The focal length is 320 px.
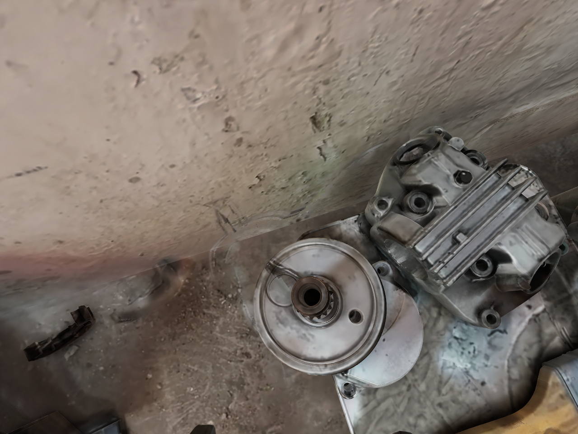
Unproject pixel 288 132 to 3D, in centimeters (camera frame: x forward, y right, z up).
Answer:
(26.5, 0.0, 7.0)

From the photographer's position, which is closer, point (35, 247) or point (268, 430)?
point (35, 247)

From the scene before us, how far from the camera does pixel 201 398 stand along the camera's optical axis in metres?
0.510

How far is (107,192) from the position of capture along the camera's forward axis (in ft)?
0.870

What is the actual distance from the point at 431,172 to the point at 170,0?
0.206m

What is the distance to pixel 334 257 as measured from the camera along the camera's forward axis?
0.247 meters

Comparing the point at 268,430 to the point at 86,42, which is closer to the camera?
the point at 86,42

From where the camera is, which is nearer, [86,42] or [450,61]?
[86,42]

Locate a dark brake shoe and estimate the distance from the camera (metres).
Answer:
(40, 347), 0.500 metres

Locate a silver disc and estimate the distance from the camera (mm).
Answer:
[311,334], 234 mm

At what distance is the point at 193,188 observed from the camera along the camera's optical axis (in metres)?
0.307

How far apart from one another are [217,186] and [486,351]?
0.281m

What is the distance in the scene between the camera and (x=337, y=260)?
0.246 metres

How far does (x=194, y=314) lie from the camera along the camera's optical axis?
54.2 cm

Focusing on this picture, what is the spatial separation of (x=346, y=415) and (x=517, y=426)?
12.5 cm

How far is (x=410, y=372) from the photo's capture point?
0.268 meters

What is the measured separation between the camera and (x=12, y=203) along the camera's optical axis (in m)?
0.238

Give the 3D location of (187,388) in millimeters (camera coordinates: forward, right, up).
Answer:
(515, -163, -274)

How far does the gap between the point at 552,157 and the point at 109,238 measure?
717mm
